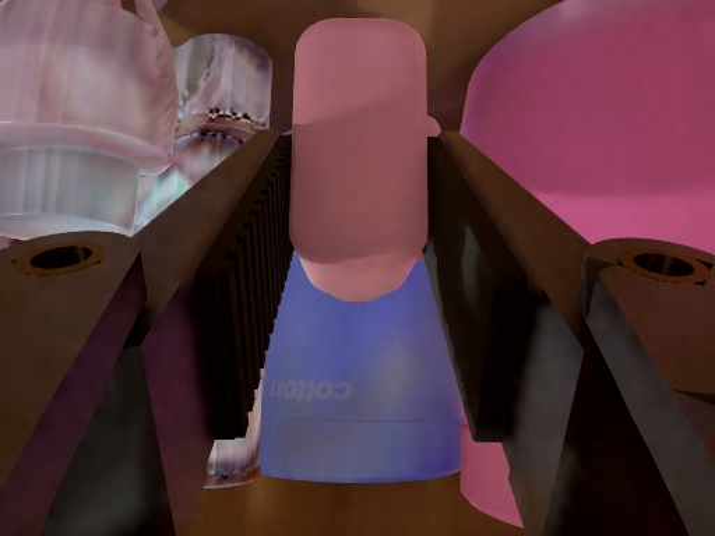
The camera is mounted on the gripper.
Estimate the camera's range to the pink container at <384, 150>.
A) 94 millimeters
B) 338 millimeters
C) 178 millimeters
A
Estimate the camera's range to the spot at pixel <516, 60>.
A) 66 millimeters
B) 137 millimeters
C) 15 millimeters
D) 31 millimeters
B
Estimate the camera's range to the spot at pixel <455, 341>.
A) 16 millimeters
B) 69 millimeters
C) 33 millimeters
B
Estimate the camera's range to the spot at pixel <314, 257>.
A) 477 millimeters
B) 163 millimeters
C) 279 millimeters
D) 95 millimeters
D
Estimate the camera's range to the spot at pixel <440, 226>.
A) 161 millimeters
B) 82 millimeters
B
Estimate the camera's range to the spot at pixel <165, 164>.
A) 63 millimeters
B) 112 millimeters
B
